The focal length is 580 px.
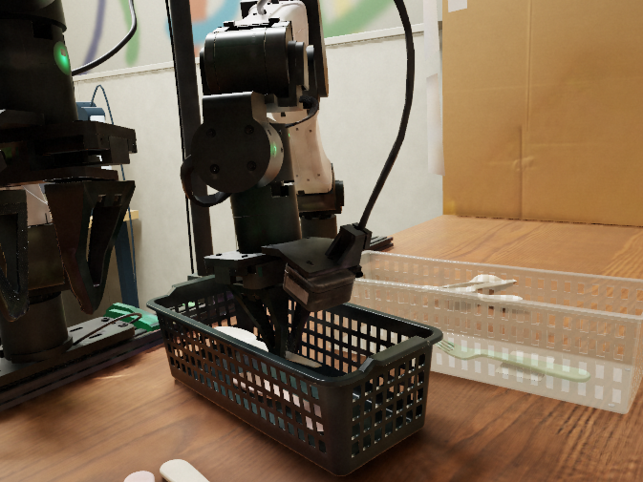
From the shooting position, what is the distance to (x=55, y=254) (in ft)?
1.841

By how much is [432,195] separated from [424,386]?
108.2 centimetres

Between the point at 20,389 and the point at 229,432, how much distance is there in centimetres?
23.2

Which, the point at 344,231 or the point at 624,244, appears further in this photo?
the point at 624,244

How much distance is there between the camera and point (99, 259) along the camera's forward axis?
0.336 metres

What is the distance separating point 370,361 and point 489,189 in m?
1.061

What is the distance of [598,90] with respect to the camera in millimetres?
1193

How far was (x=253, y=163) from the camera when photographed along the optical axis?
401 millimetres

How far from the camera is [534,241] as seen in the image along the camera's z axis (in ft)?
3.691

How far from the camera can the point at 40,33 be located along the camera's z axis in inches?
12.13

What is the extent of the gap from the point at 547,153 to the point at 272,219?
98.1cm

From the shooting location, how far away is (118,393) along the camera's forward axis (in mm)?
580

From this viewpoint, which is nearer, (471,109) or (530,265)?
(530,265)

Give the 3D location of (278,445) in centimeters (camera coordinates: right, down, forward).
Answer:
(-3.5, 16.7, 47.0)

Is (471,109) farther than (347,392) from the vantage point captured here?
Yes

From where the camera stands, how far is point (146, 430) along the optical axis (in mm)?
505

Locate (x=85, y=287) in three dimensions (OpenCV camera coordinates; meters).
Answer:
(-0.129, 0.026, 0.316)
